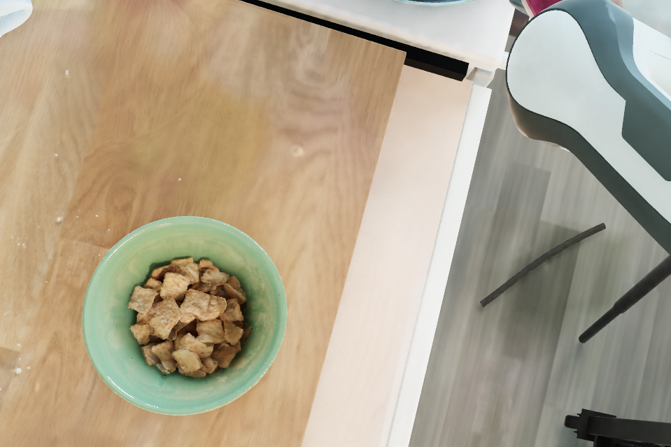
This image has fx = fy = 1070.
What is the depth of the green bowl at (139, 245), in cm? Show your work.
Physical span ≈ 15.7 cm
Opposite edges: (110, 388), (257, 242)
Span in pixels = √((257 − 110)² + (388 − 242)²) = 207 px
Depth = focal length × physical span ÷ span in pixels = 1070 × 15.7 ÷ 207 = 81.2 cm
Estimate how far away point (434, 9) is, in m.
1.001
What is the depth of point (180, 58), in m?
0.944
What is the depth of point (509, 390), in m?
1.876
